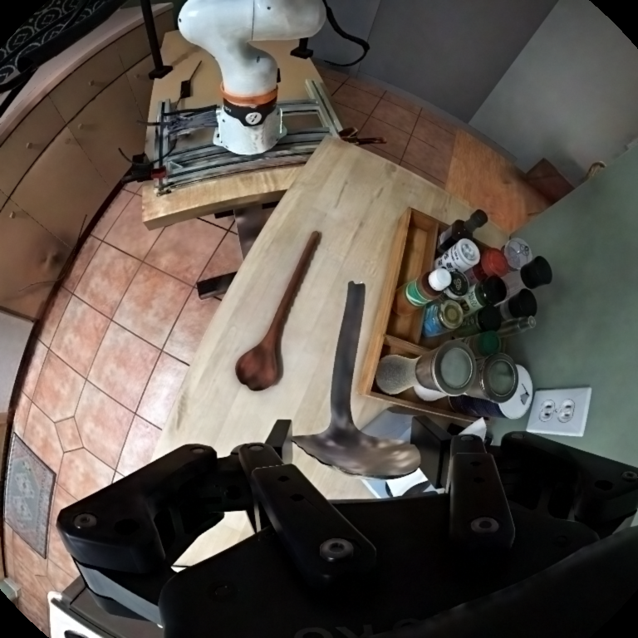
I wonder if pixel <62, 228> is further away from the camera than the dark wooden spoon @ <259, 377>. yes
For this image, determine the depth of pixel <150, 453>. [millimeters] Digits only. 1163
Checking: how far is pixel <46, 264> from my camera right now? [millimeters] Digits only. 1045
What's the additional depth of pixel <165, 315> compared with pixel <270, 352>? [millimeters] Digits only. 872
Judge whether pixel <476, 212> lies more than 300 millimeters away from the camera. yes
